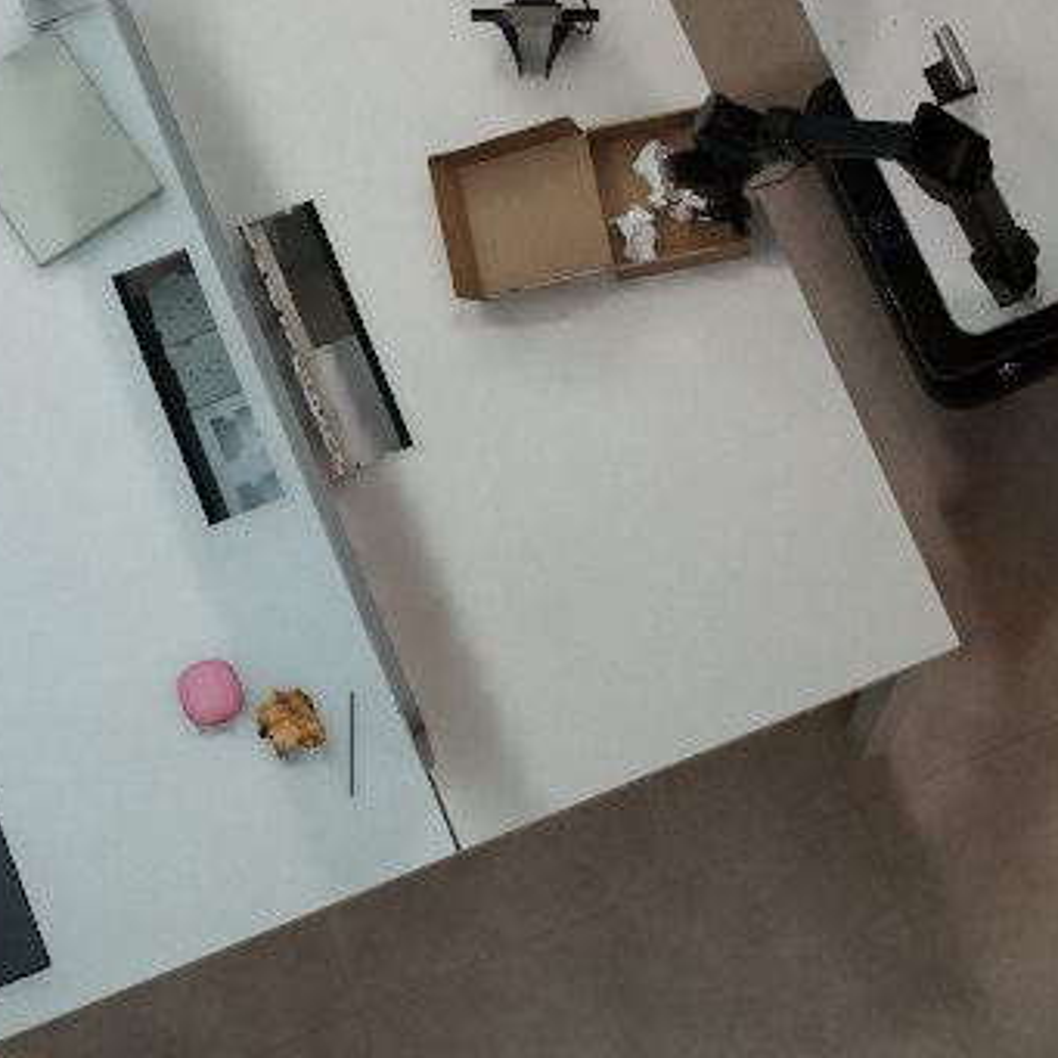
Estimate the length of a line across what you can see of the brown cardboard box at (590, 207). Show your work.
True size: about 20.9 cm
Edges: (573, 118), (602, 269)
Size in pixels = sqrt((602 - 573)^2 + (269 - 118)^2) = 154 px
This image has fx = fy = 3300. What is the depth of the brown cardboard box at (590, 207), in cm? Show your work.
Distance = focal length * true size / size in pixels = 3300 * 20.9 / 154 = 447.9 cm
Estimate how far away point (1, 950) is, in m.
4.197
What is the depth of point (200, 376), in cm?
450.6
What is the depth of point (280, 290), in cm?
445.7
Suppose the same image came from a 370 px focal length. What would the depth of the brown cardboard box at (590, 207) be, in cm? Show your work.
Distance = focal length * true size / size in pixels = 370 * 20.9 / 154 = 50.2 cm
